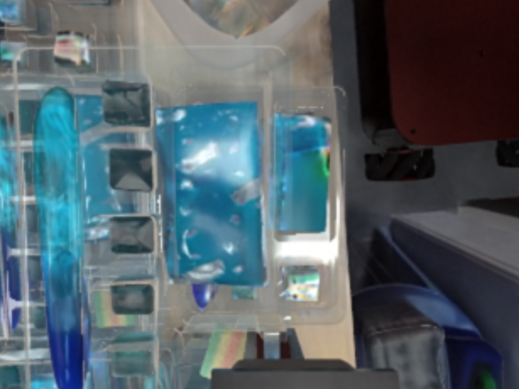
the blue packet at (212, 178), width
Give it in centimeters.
4 cm
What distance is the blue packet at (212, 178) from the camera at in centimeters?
13 cm
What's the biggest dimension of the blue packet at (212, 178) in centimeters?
7 cm
